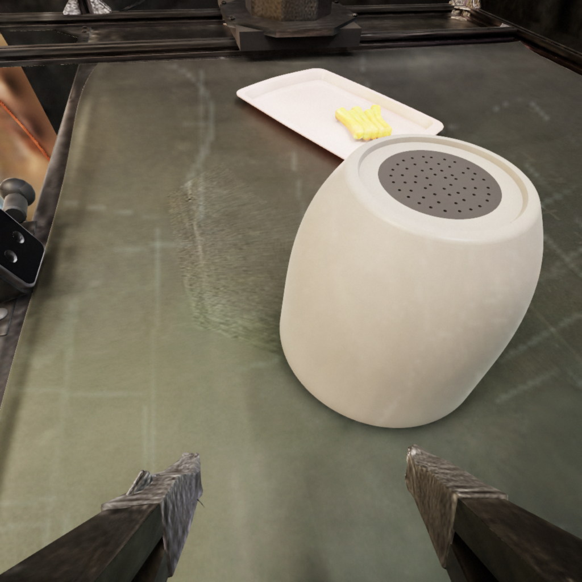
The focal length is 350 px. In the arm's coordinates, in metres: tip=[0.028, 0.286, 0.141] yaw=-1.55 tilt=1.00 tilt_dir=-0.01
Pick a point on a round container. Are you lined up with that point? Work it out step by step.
Round container: at (387, 226)
Where the gripper would land if it went straight down: (295, 494)
Offset right in the image: about 0.027 m
Offset up in the image: about 0.064 m
Image right, in the arm's axes = (cos(yaw), sin(yaw)) = (cos(-1.55), sin(-1.55)) = (0.021, -1.000)
Image up, in the arm's axes = (-sin(yaw), cos(yaw)) = (1.000, 0.021)
Move = offset right * image right + offset up * image up = 0.027 * (0.021, -1.000) + 0.064 * (1.000, 0.021) = (0.065, -0.026) m
Goal = tip + move = (0.028, 0.286) + (0.065, -0.026) = (0.093, 0.260) m
Distance to move = sqrt(0.065^2 + (-0.026)^2) = 0.070 m
Lined up (within 0.02 m)? 0.070 >= 0.02, so no
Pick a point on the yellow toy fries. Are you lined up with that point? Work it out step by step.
Yellow toy fries: at (369, 118)
Where the gripper would land if it went straight down: (295, 494)
Offset right in the image: about 0.087 m
Offset up in the image: about 0.363 m
Image right, in the arm's axes = (cos(yaw), sin(yaw)) = (cos(-1.55), sin(-1.55)) = (0.021, -1.000)
Image up, in the arm's axes = (-sin(yaw), cos(yaw)) = (1.000, 0.021)
Move = offset right * image right + offset up * image up = 0.087 * (0.021, -1.000) + 0.363 * (1.000, 0.021) = (0.365, -0.079) m
Goal = tip + move = (0.028, 0.286) + (0.365, -0.079) = (0.393, 0.207) m
Distance to move = sqrt(0.365^2 + (-0.079)^2) = 0.373 m
Lined up (within 0.02 m)? 0.373 >= 0.02, so no
